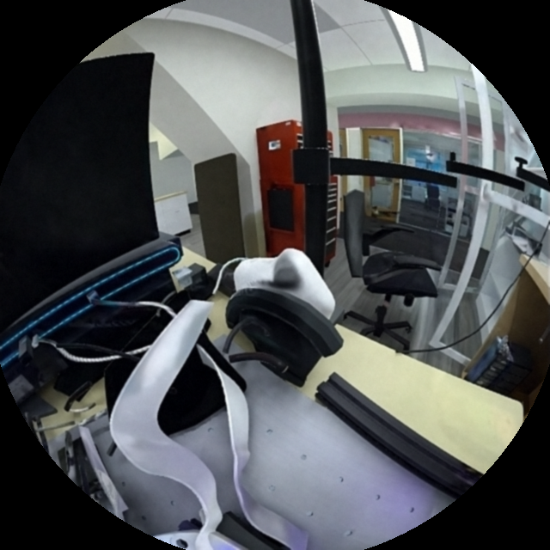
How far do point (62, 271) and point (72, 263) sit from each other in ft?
0.069

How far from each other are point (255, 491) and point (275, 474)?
2.3cm

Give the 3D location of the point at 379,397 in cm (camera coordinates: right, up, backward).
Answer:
(11.3, -13.2, -16.6)

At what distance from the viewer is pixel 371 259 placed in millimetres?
1293

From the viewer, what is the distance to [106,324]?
0.228m

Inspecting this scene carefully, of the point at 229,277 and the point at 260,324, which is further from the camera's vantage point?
the point at 229,277

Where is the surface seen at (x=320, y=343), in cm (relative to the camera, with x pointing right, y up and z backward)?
(3.3, -5.0, -13.6)

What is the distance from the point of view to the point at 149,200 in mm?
197

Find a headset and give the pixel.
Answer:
[286,324]

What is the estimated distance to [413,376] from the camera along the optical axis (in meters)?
0.177

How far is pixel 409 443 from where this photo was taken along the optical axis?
9.8 centimetres

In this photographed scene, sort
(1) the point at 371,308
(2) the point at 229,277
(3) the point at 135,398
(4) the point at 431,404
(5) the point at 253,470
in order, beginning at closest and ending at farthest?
(3) the point at 135,398 → (5) the point at 253,470 → (4) the point at 431,404 → (2) the point at 229,277 → (1) the point at 371,308

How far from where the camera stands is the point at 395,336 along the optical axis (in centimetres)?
111.5

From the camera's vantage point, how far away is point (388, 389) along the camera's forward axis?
17.2 cm

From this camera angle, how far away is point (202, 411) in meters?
0.148

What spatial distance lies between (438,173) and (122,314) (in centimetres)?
56.0

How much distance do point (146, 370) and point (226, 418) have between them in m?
0.102

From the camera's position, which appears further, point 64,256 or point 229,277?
point 229,277
